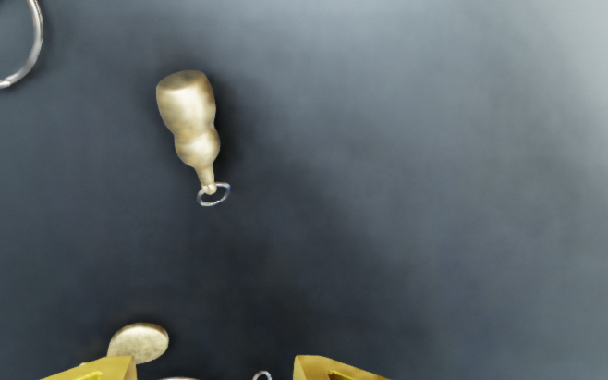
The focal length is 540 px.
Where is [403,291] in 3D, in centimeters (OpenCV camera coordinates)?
(2.6, 2.8, 14.8)

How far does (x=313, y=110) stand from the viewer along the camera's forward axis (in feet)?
0.39

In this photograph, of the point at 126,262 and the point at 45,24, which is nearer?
the point at 45,24

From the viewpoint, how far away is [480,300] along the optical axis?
0.508 ft

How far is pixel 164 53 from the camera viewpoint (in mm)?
108

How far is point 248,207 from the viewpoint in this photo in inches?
5.02

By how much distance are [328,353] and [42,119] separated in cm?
9.9

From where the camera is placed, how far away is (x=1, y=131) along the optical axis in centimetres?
10.7

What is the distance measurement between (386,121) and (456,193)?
27 mm

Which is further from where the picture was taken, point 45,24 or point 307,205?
point 307,205

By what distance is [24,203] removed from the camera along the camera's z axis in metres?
0.12

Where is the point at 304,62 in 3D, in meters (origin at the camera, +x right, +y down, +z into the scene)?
(-0.001, -0.026, 0.115)

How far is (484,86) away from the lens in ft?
0.41

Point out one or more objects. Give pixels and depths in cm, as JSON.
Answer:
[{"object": "brass gourd charm", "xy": [193, 128], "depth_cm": 10.5}]

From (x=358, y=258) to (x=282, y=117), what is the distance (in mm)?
44

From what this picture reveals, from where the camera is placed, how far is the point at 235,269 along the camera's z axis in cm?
13.5

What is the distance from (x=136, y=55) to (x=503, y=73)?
7.7 cm
